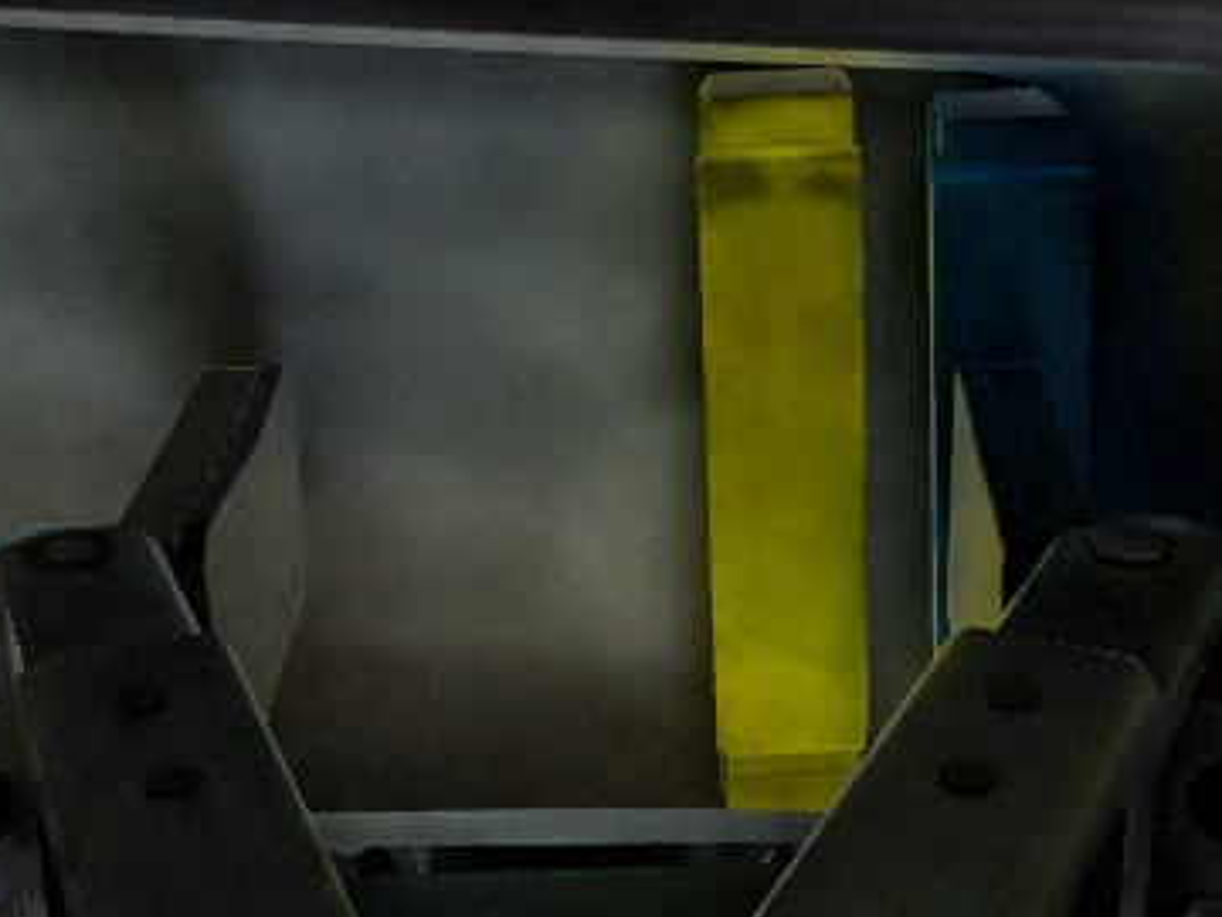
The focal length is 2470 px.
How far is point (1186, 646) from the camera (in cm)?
14.7
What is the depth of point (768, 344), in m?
0.199
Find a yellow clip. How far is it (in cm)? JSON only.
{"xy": [785, 164], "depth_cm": 19.4}
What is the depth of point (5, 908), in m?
0.202
